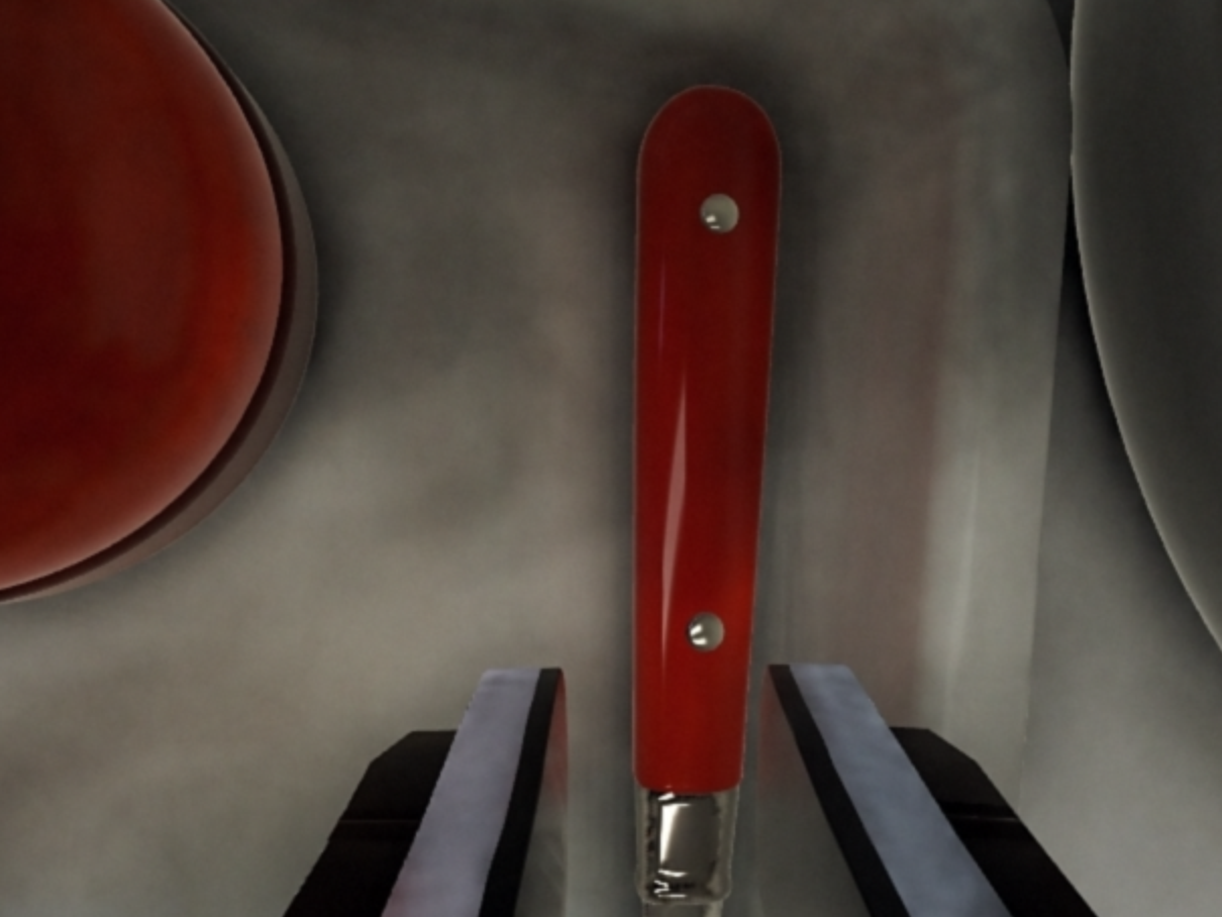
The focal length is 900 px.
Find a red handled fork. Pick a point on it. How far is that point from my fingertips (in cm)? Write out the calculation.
Where the fingertips would meet: pixel (664, 786), depth ≈ 7.7 cm
Red handled fork: pixel (697, 421), depth ≈ 10.8 cm
Ahead = object depth − fingertip depth = 10.8 − 7.7 = 3.1 cm
Right of the fingertips ≈ 0.5 cm
Down from the fingertips ≈ -3.3 cm
Straight-line distance = √(ahead² + right² + down²) = √(3.1² + 0.5² + (-3.3)²) = 4.6 cm
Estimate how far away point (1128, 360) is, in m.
0.115
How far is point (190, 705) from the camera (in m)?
0.105
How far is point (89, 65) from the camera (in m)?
0.071
